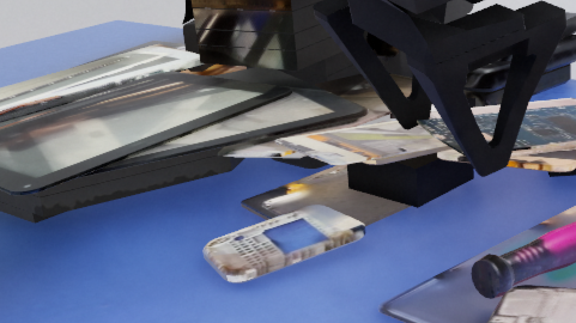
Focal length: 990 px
Prompt: Could you estimate how far the white phone housing at (258,239) is from the camera (meters)? Digits only.
Response: 0.460

Prompt: Not the pixel distance, the real one: how far is the tablet touch screen at (46,159) from the white phone housing at (258,239) (meters)? Digits only.
Response: 0.133

Prompt: What distance separates the point at (175,135) from the camera (meters)? Digits only.
Response: 0.538

Prompt: How far does the camera sit from the tablet touch screen at (46,159) (meters)? Digits only.
Response: 0.519

